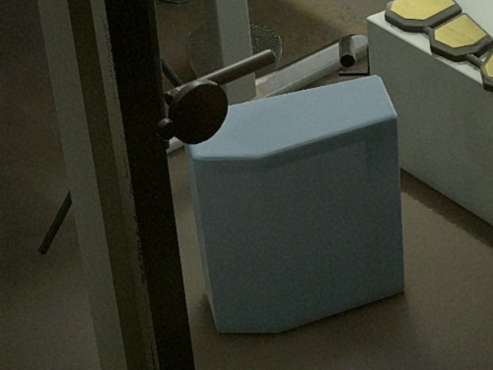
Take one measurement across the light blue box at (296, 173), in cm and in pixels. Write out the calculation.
Actual span ≈ 42.0 cm
Endpoints: (285, 93), (318, 319)
Span in pixels = √((318 − 285)² + (319 − 93)²) = 228 px
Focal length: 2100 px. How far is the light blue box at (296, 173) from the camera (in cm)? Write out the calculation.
Depth = focal length × actual span ÷ span in pixels = 2100 × 42.0 ÷ 228 = 386.8 cm
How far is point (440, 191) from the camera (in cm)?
412.7
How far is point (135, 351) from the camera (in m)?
2.739
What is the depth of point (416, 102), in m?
4.066
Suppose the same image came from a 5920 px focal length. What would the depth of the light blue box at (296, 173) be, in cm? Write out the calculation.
Depth = focal length × actual span ÷ span in pixels = 5920 × 42.0 ÷ 228 = 1090.5 cm
